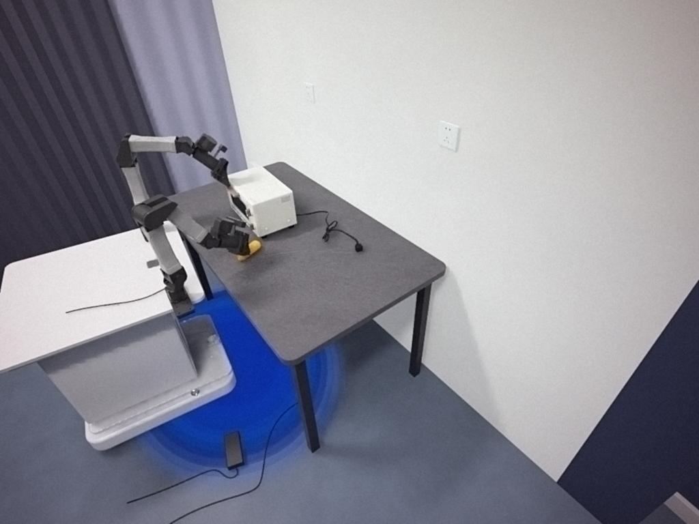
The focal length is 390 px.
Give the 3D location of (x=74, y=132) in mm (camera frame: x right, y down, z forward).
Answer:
(-1724, -814, 2417)

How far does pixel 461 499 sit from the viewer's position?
1.620 meters

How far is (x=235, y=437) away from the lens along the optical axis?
182.2 cm

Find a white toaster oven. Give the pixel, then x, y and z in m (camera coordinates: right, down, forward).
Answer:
[268, 200], at (-0.362, -0.277, 1.730)

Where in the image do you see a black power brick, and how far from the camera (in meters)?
(232, 457), 1.751 meters

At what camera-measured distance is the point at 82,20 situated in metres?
2.176

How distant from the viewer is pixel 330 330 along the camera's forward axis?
137.5 cm

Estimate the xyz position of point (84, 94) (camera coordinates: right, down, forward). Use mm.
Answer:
(-1624, -1026, 2365)

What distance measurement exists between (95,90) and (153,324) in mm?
1670

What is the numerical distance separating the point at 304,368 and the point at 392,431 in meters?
0.717

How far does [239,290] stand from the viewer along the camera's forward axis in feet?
5.114

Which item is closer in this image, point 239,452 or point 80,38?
point 239,452

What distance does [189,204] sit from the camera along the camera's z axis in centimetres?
212.5

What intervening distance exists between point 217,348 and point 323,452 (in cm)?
79.6

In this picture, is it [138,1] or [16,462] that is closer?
[16,462]

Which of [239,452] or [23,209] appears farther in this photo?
[23,209]

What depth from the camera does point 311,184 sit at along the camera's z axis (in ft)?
7.420

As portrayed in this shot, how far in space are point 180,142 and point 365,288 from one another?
3.338ft

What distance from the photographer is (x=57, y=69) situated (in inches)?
88.18
